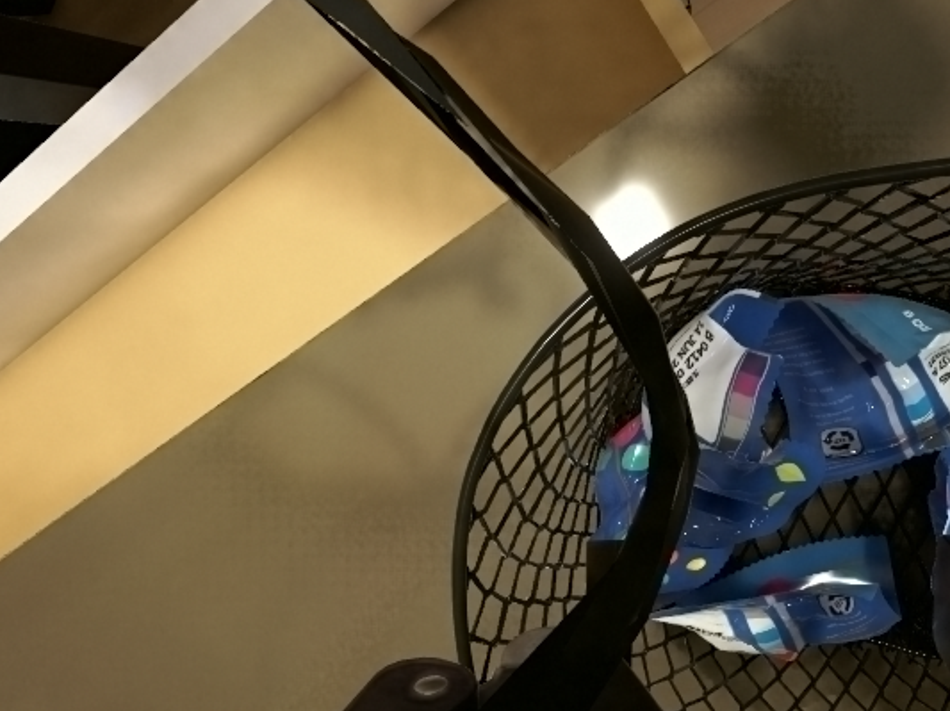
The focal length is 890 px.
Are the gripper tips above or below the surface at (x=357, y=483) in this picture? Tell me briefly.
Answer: The gripper tips appear below the surface at (x=357, y=483) in the picture.
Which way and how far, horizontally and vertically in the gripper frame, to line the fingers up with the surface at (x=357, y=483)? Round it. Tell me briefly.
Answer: Go 12 cm left and 4 cm down.
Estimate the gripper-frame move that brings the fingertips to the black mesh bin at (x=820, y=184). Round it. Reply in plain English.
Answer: 1 cm right, 7 cm up and 2 cm forward in the hand's frame.
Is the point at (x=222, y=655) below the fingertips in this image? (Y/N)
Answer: Y.
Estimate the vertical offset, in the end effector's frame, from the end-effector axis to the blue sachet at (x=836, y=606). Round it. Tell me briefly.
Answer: A correction of 5 cm down.
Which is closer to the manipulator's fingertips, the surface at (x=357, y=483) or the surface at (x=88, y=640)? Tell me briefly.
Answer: The surface at (x=357, y=483) sits closer.
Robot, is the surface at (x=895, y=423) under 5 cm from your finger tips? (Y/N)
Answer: N.
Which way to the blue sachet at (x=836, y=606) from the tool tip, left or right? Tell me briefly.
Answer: I'm going with right.
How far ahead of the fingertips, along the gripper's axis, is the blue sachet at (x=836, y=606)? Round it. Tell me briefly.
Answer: 8 cm or so.
